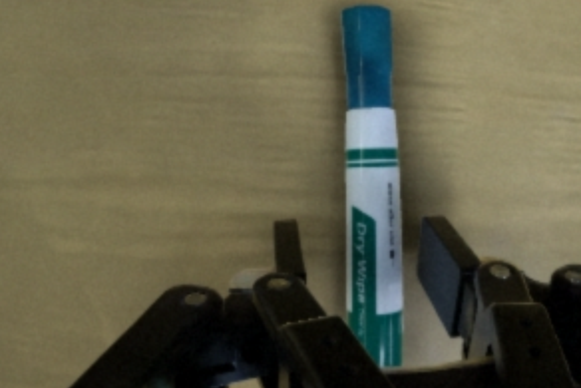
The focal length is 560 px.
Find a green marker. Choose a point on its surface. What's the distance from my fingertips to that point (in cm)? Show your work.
Where the fingertips would meet: at (357, 244), depth ≈ 17.2 cm
Green marker: at (373, 263), depth ≈ 16.9 cm
Forward = object depth − fingertip depth = 16.9 − 17.2 = -0.3 cm
Right of the fingertips ≈ 0.5 cm
Down from the fingertips ≈ 0.6 cm
Total distance = √(forward² + right² + down²) = √((-0.3)² + 0.5² + 0.6²) = 0.8 cm
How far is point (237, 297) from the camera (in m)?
0.127
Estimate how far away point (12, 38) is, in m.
0.188
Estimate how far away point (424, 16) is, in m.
0.190
